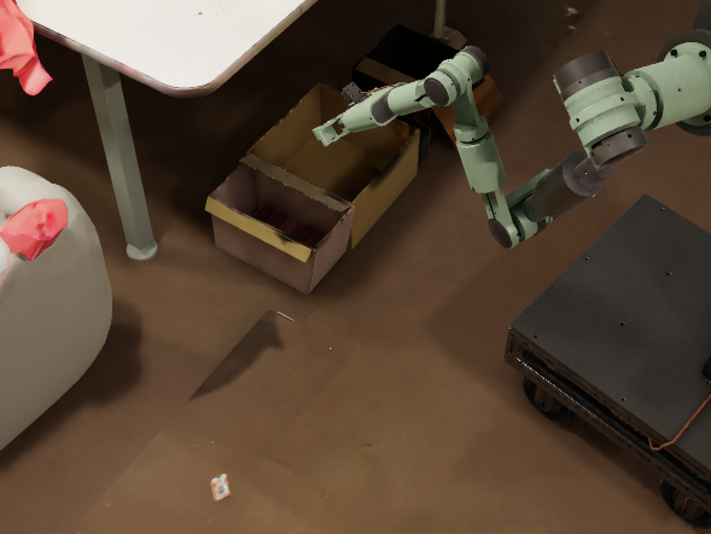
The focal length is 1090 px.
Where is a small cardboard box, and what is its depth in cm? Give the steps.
Pixel: (239, 228)
Edges: (216, 189), (341, 256)
Size in the image = sqrt((341 - 216)^2 + (256 - 189)^2) = 142 px
Physical size: about 36.5 cm
Distance from the camera = focal length * physical size / size in the image = 1090 * 36.5 / 142 = 280.2 cm
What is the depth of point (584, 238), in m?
3.003
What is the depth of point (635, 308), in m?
2.398
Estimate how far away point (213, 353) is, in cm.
266.7
